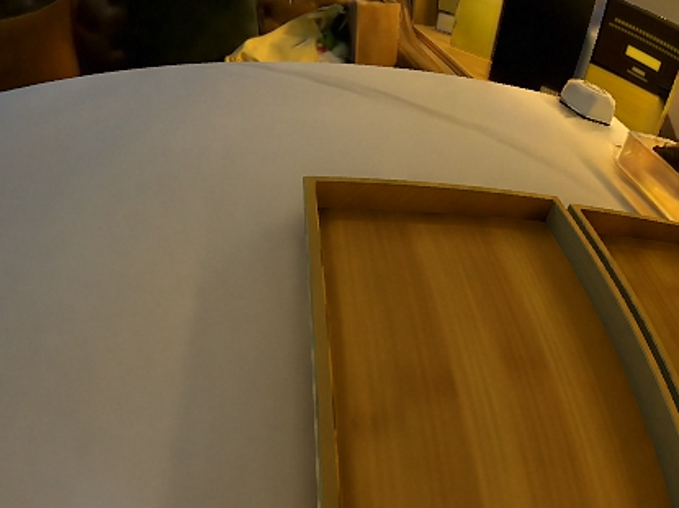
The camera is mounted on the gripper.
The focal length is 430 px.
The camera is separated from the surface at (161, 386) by 5 inches.
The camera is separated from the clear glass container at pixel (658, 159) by 11 inches.
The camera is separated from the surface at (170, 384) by 5 inches.
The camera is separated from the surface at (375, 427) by 5 inches.
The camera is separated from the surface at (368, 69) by 16 inches.
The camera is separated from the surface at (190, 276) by 7 inches.
